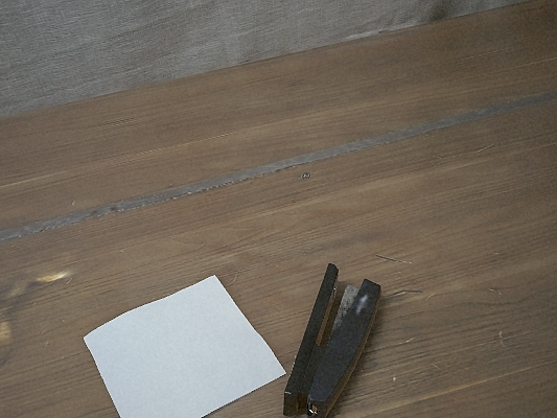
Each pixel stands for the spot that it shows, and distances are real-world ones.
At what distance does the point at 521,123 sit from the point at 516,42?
21.1 centimetres

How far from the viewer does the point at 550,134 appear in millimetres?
876

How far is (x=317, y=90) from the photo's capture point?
1.00 m

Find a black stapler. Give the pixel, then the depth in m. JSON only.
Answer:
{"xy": [350, 326], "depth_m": 0.638}

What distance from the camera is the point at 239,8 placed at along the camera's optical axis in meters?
1.01

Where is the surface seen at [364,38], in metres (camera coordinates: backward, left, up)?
(-1.098, -0.135, 0.269)

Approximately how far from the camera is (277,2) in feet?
3.36

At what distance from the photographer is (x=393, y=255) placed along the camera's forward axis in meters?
0.74

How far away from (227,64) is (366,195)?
37.1 cm

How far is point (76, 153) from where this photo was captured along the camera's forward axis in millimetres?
931

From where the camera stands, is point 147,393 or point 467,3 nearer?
point 147,393

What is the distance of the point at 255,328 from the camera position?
684 millimetres

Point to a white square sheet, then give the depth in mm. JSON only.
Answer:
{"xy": [188, 332], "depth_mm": 685}

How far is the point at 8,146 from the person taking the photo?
3.136 ft

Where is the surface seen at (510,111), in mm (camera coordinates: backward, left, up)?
(-920, -304, 128)

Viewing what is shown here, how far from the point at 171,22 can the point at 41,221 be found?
356 millimetres

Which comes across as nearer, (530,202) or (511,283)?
(511,283)

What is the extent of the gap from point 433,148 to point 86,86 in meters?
0.51

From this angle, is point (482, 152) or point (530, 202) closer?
point (530, 202)
